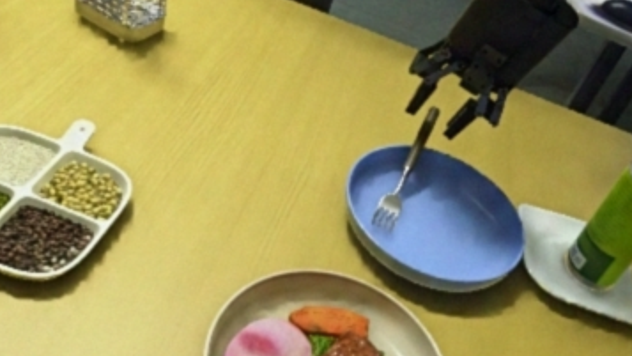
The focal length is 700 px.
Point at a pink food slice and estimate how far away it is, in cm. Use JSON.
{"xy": [250, 348], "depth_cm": 57.5}
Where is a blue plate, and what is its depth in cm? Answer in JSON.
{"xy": [468, 232], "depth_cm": 79.7}
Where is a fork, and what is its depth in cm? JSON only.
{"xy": [425, 130], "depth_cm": 83.6}
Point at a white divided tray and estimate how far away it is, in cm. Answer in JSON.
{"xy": [75, 151], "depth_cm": 68.0}
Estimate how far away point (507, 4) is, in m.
0.68
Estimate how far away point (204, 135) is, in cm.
78.8
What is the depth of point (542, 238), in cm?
83.3
